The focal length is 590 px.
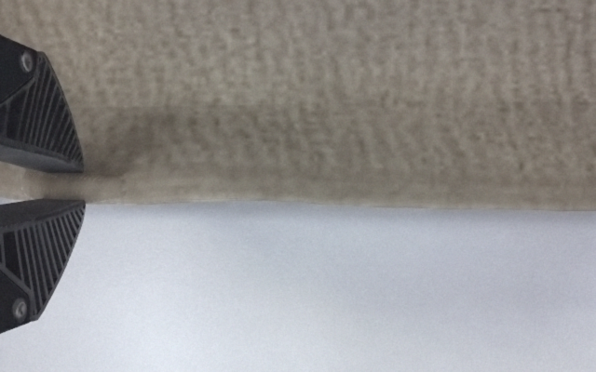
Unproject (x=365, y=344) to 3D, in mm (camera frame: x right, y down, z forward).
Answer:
(32, 74, 277)

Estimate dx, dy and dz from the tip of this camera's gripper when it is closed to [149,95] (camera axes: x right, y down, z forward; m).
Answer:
(0.022, -0.034, 0.023)

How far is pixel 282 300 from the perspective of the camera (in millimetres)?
272

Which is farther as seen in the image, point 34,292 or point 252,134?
point 252,134

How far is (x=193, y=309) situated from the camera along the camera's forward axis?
278mm

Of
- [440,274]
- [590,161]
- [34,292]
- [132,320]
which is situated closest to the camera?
[34,292]

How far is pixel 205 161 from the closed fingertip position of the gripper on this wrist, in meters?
0.047

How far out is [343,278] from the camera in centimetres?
26.5

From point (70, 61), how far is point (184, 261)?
99 millimetres

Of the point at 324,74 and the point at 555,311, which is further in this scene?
the point at 555,311

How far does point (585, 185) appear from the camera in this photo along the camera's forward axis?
0.208m

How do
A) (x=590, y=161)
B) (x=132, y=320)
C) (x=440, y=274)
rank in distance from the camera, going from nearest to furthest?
(x=590, y=161) < (x=440, y=274) < (x=132, y=320)

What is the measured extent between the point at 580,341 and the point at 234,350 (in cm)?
16.0

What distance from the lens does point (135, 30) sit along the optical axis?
0.222 meters

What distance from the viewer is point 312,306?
0.892 ft

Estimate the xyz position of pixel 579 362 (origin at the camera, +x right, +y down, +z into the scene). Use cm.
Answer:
(12.9, 8.1, 27.1)

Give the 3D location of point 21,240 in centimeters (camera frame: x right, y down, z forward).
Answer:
(-6.8, 1.3, 14.6)

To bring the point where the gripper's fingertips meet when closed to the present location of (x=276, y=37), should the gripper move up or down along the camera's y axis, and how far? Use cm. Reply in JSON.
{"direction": "up", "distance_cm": 5.5}

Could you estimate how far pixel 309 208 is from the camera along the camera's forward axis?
254mm

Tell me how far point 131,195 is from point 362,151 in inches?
3.26

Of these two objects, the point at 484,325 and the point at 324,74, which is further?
the point at 484,325

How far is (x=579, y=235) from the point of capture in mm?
248

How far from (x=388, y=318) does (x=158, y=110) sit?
139 millimetres

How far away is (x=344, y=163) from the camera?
0.213 m

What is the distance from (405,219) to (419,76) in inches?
2.57

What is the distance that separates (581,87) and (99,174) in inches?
6.78

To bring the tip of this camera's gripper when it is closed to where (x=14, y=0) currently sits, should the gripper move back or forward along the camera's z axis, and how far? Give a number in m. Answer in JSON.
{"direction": "forward", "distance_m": 0.027}
